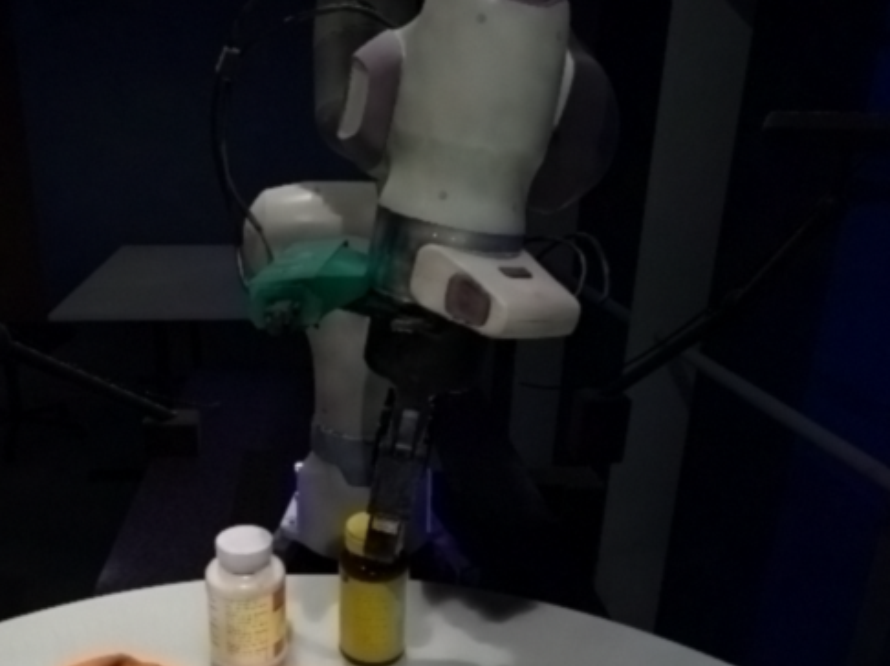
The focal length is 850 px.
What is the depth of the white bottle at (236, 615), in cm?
59.9
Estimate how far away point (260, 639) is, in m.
0.590
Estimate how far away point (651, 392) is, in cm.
214.1
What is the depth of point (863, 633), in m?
1.281
